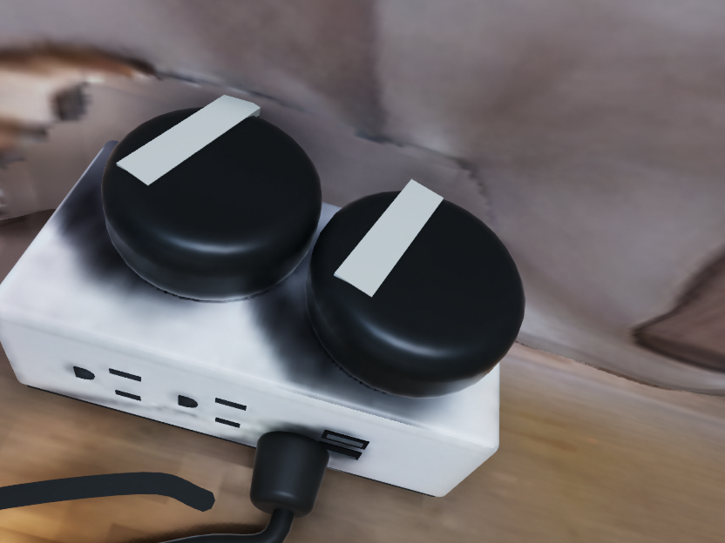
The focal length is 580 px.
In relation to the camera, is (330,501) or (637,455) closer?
(330,501)

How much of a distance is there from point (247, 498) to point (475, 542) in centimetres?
7.3

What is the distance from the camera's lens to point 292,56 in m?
0.150

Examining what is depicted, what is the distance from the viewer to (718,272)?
0.162 meters

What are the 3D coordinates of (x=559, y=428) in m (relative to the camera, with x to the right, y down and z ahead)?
(0.073, 0.058, 0.219)

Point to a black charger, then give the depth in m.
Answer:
(210, 204), 0.148 m

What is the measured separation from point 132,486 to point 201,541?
0.032m

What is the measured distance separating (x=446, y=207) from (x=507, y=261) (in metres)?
0.023

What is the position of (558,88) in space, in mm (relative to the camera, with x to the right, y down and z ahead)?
(43, -40, 126)

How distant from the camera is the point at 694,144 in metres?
0.133

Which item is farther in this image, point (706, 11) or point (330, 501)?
point (330, 501)

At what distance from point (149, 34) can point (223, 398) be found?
0.103 m

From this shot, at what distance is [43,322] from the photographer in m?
0.145

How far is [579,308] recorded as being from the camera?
0.199m

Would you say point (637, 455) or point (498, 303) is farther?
point (637, 455)

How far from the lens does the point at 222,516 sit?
0.572ft

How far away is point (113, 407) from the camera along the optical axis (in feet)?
0.579

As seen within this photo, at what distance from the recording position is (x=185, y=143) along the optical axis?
0.157 m
